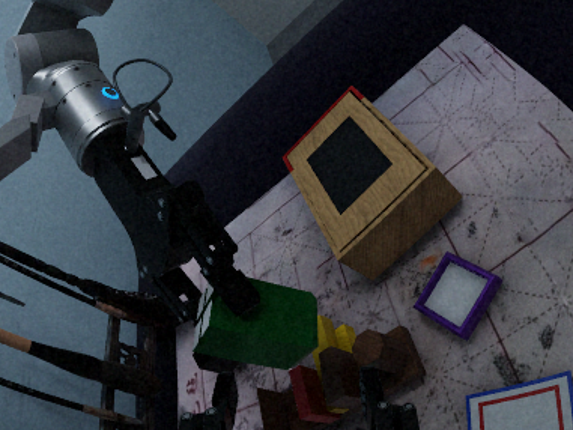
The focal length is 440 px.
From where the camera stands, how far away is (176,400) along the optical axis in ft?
1.61

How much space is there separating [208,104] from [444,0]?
1018mm

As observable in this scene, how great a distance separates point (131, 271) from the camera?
2.356ft

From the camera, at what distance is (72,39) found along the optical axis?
12.67 inches

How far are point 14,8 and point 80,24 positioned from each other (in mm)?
223

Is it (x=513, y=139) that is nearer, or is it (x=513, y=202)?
(x=513, y=202)

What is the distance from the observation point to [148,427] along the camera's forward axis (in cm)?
41.5

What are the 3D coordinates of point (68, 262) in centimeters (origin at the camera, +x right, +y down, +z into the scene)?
(-33.2, 7.9, 62.1)

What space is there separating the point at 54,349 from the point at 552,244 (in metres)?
0.42

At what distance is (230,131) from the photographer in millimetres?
692

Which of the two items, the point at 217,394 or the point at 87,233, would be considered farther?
the point at 87,233

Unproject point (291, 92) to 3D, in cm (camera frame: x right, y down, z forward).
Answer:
(0.7, -17.4, 61.5)

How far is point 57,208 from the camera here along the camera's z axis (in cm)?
66.3

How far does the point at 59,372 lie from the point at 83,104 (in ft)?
1.28

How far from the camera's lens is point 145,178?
0.27m

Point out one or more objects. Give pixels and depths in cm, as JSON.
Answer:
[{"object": "card", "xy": [539, 417], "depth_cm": 22.9}, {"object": "case", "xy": [409, 224], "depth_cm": 34.3}, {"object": "green block", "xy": [220, 330], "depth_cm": 23.2}, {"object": "thin black brush", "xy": [93, 412], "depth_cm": 36.9}, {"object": "wooden box lid", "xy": [364, 176], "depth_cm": 36.2}]

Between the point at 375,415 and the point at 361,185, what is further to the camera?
the point at 361,185

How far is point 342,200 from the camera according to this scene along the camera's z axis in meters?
0.37
